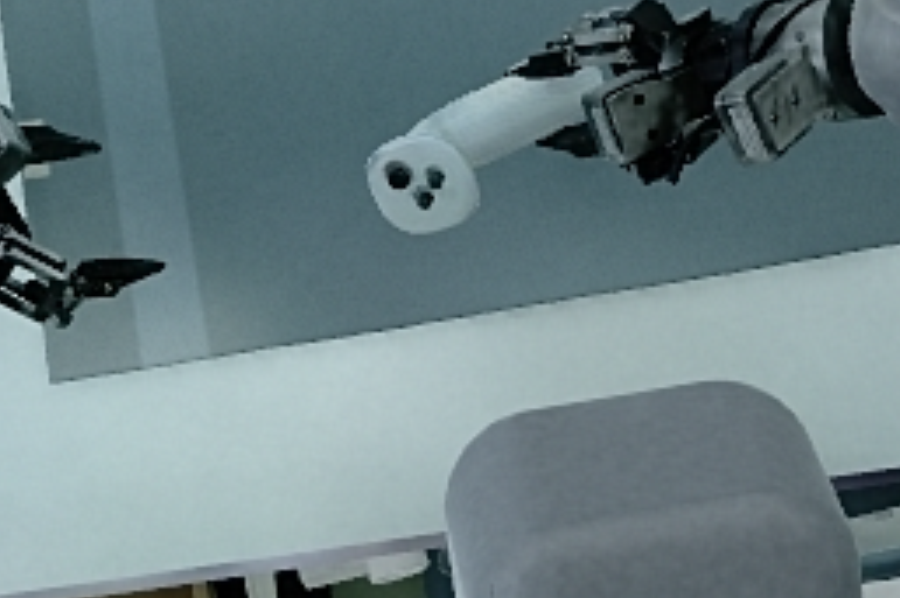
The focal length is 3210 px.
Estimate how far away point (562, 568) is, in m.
1.167
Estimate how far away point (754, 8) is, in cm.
170.4
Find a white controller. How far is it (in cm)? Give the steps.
Pixel: (418, 201)
Opposite edges: (380, 209), (598, 73)
Size in the image = sqrt((598 - 380)**2 + (209 - 73)**2) = 257 px
Actual size ~ 14.8 cm
Distance from the camera = focal length * actual size / size in the image = 3210 * 14.8 / 257 = 184.9 cm
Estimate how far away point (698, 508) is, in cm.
118.3
